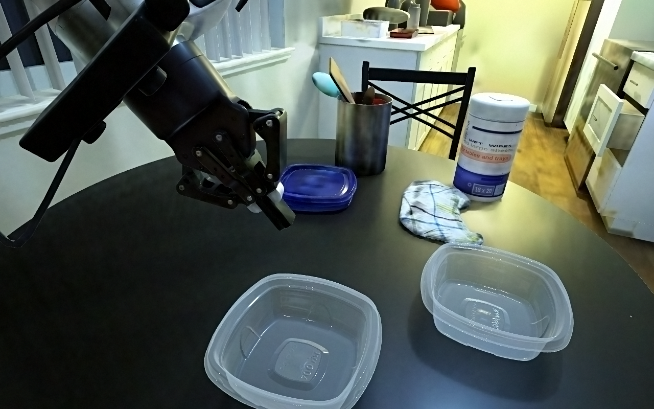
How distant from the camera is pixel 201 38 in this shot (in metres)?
1.39

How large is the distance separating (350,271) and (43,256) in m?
0.49

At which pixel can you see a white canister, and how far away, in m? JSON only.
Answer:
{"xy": [482, 179], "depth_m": 0.763}

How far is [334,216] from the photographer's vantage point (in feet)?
2.37

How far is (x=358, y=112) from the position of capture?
2.665ft

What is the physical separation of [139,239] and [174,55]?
45.5 cm

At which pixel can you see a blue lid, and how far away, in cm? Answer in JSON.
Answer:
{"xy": [329, 182], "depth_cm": 79.2}

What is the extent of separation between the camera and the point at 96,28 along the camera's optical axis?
0.827 feet

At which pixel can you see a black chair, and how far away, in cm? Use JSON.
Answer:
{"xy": [432, 75], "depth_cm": 156.9}

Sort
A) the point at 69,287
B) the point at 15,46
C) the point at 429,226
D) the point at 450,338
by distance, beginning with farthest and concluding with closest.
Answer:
1. the point at 429,226
2. the point at 69,287
3. the point at 450,338
4. the point at 15,46

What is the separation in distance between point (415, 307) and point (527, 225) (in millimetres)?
346

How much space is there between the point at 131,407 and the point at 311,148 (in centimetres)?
77.7

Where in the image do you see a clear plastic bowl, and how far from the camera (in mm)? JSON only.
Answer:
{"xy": [511, 292], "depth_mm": 535}

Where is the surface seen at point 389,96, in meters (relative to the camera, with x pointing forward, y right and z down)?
(0.875, 0.147, -0.255)

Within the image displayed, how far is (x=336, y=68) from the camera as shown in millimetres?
816

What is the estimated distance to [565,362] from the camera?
0.44 m

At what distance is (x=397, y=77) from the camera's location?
159.2cm

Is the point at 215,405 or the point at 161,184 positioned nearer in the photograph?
the point at 215,405

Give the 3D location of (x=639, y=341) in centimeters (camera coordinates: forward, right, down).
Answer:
(47.1, 39.9, 17.5)

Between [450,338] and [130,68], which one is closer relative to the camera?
[130,68]

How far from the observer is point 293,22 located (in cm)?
199.0
